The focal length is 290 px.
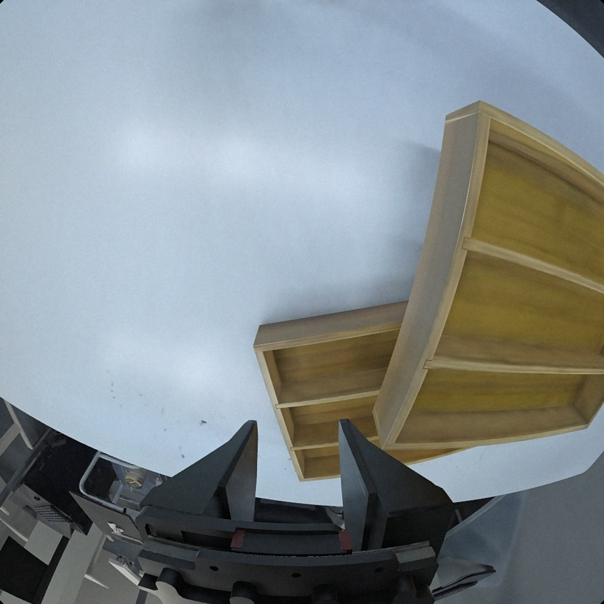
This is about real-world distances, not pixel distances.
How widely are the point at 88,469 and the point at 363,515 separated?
130.2 cm

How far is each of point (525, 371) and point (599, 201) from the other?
0.15m

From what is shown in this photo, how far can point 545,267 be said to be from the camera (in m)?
0.12

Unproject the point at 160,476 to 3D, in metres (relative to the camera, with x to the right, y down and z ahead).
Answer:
(-0.641, 0.791, 1.058)

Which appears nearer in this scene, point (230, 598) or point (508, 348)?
point (230, 598)

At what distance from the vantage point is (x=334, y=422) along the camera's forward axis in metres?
0.32

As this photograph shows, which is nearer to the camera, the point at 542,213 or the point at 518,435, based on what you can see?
the point at 542,213

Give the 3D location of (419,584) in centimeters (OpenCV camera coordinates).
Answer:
(3.2, 7.6, 4.8)

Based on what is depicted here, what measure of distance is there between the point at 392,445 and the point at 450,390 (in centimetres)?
6.5

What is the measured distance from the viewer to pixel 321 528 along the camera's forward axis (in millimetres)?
62

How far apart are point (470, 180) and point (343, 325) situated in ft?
0.53

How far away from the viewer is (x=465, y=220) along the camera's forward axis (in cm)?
11.8

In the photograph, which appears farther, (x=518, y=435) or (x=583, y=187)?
(x=518, y=435)

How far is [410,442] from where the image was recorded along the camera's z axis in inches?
6.81

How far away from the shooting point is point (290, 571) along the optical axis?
4.8 centimetres

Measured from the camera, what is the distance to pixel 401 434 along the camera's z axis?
18.0 cm

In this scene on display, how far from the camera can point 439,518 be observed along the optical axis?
0.213 feet

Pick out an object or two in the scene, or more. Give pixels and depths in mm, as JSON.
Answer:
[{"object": "wooden utensil box", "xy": [488, 266], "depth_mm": 161}]
